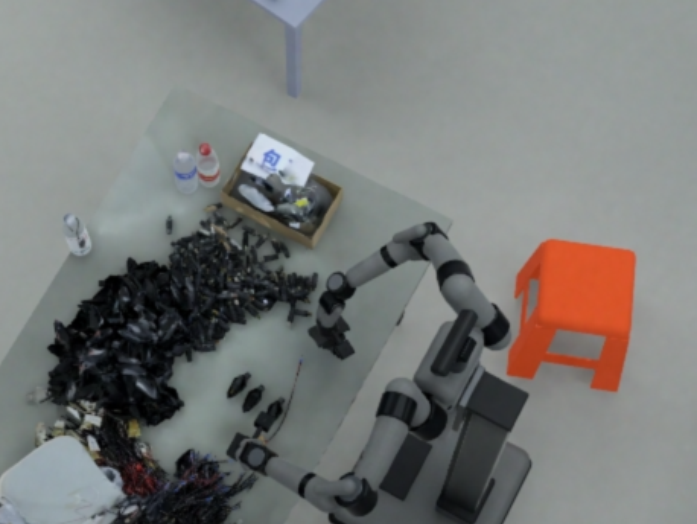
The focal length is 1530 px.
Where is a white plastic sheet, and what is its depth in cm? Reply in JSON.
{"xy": [46, 500], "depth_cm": 408.2}
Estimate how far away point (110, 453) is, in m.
4.179
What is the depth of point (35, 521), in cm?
406.9
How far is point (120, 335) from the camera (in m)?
4.266
